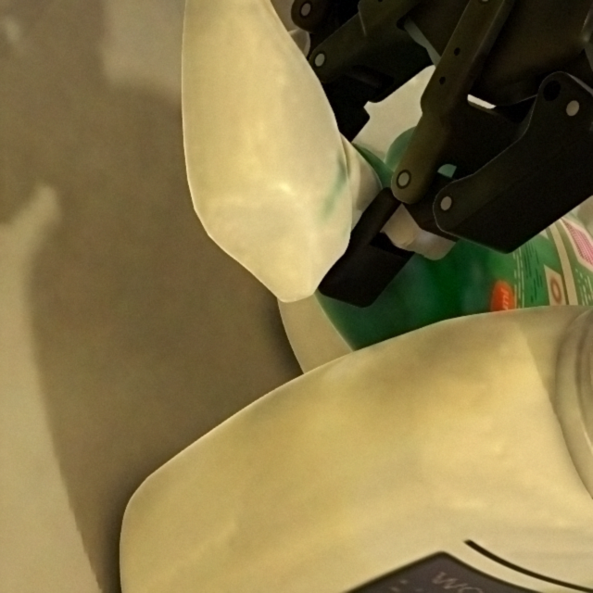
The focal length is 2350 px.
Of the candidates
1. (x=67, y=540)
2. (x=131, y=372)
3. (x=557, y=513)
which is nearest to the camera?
(x=557, y=513)

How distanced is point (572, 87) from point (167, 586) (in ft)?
0.630

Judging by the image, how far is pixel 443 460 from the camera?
62.3 centimetres

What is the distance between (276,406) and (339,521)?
43 millimetres

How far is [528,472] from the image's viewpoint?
2.029 feet

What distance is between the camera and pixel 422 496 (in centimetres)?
62.8

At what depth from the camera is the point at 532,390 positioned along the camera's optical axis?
0.626m

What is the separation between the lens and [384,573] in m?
0.650

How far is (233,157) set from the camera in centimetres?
64.0

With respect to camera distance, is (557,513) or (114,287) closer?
(557,513)

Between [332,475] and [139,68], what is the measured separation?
228mm

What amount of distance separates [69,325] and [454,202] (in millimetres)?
159

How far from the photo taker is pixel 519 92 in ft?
2.168

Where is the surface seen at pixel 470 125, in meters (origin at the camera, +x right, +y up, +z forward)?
(0.049, 0.048, 0.661)

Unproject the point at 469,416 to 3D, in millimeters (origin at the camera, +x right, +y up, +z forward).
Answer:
(46, -32, 623)

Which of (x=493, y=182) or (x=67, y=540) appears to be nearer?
(x=493, y=182)

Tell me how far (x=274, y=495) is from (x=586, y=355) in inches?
3.89

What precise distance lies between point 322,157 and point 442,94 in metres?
0.038

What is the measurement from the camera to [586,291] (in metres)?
0.811

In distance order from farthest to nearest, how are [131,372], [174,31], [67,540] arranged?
[174,31], [131,372], [67,540]

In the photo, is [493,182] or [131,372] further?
[131,372]

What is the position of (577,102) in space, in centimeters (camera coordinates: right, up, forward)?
(7.5, 5.2, 62.3)

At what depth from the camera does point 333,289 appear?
0.684 metres
